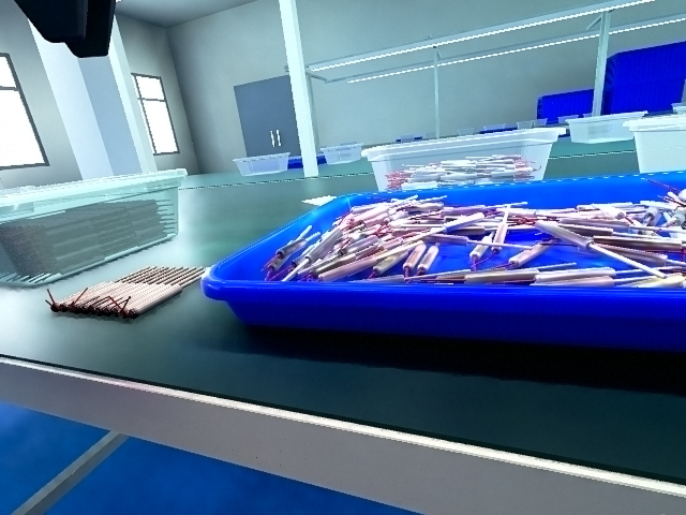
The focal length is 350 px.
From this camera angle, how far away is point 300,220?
0.265m

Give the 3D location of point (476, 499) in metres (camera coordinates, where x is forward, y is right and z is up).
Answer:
(0.098, 0.037, -0.068)

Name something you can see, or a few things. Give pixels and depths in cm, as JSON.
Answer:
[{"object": "slim cylinder", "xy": [461, 239], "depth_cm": 21.8}, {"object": "large clear box", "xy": [105, 231], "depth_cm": 31.8}]

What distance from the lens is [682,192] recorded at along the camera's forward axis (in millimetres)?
201

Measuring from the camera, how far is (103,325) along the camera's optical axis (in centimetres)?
19.3

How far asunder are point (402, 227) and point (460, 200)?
0.101 metres

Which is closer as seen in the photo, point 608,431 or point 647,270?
point 608,431

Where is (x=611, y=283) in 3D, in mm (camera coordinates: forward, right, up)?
(154, 118, -12)

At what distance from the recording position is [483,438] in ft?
0.312

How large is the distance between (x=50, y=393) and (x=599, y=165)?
2.252 ft

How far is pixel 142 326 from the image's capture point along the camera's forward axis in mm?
186

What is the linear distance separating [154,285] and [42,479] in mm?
1304

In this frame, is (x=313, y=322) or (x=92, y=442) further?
(x=92, y=442)

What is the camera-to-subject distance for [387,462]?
4.14 inches

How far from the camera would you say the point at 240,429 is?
124 millimetres

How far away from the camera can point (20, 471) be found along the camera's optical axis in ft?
3.565

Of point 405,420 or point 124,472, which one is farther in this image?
point 124,472

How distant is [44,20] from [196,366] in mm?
154
